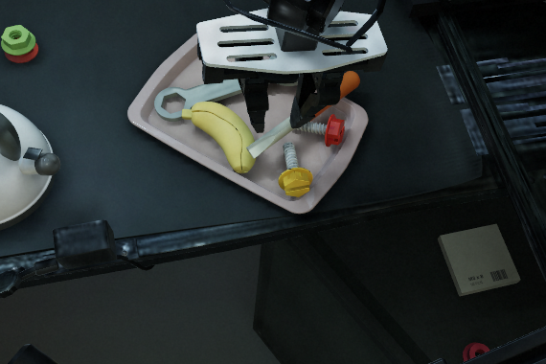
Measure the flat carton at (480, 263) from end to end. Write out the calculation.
Real span: about 7.8 cm
Edge pixels: (467, 230), (490, 289)
Apparent span = sqrt((490 - 467)^2 + (289 - 230)^2) = 63 px
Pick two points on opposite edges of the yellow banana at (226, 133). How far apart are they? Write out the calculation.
Real span: about 8.4 cm
Edge pixels: (196, 103), (254, 161)
Apparent span = sqrt((254 - 196)^2 + (161 - 103)^2) = 82 px
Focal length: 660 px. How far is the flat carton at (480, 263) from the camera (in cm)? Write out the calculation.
Depth = focal length * real span / apparent span = 660 * 7.8 / 63 = 81.7 cm
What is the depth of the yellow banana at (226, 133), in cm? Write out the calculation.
Depth = focal length * real span / apparent span = 660 * 8.4 / 82 = 67.6 cm
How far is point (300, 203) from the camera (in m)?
0.640
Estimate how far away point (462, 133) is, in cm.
72.4
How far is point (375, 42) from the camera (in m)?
0.539
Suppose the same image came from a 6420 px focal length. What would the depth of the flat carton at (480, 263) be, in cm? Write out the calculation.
Depth = focal length * real span / apparent span = 6420 * 7.8 / 63 = 794.9 cm
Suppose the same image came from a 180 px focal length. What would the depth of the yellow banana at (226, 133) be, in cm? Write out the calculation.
Depth = focal length * real span / apparent span = 180 * 8.4 / 82 = 18.4 cm
